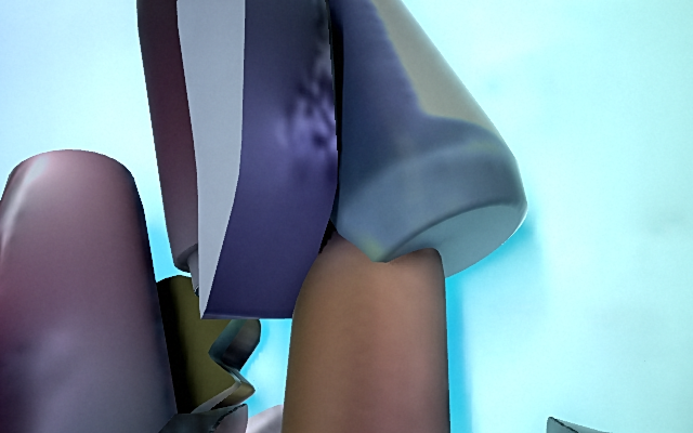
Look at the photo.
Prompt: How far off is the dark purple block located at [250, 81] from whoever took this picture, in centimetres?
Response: It's roughly 21.1 cm from the lens.

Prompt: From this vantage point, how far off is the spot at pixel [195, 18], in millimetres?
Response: It's about 239 mm away.

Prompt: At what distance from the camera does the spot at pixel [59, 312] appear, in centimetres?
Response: Maybe 21.8 cm.

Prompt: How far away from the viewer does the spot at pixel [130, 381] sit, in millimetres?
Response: The spot at pixel [130, 381] sits about 214 mm away.

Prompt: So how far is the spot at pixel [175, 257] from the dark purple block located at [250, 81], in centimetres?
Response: Around 7.1 cm.

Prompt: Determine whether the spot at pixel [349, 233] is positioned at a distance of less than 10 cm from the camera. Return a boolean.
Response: false

